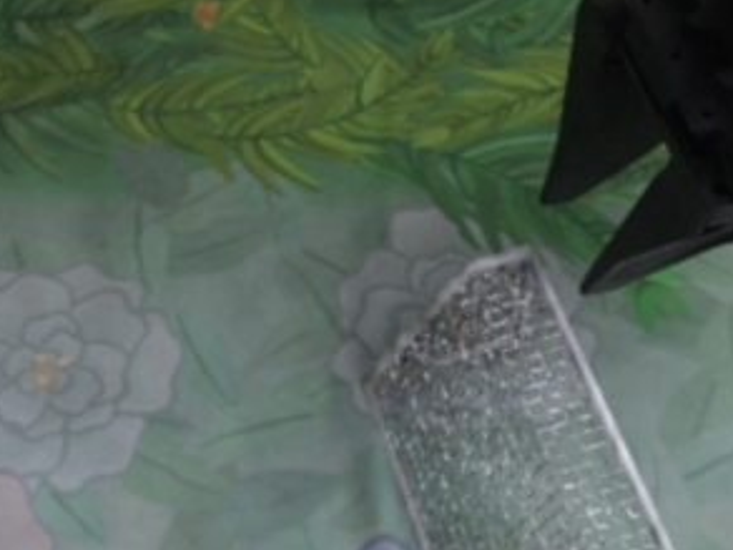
The distance between the lens and the spot at pixel (721, 317) is 53.4 centimetres.
From the lens, the spot at pixel (407, 124) is about 58.4 centimetres away.
The spot at pixel (299, 89) appears at a camera distance of 59.6 centimetres.
The spot at pixel (721, 119) lies at roughly 38.6 centimetres from the camera.
The camera's distance to the spot at pixel (330, 340) comes out to 53.4 centimetres.
From the spot at pixel (395, 385) to the spot at pixel (721, 317) it is 12.0 centimetres.
The z-distance from the camera to the spot at pixel (169, 71) is 59.8 centimetres.
The camera is separated from the spot at pixel (395, 385) by 52.3 centimetres.
